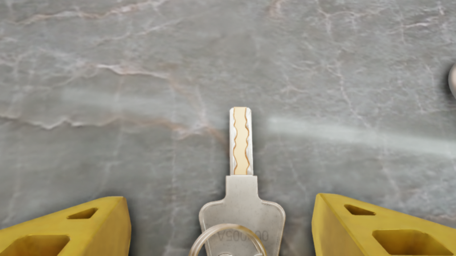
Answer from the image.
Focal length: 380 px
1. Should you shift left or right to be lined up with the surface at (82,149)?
Looks like left.
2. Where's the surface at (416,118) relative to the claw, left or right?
The answer is right.
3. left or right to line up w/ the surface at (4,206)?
Left.
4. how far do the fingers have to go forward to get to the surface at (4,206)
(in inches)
I'd say 0.2in.
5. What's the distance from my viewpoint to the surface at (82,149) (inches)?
4.4in, roughly.
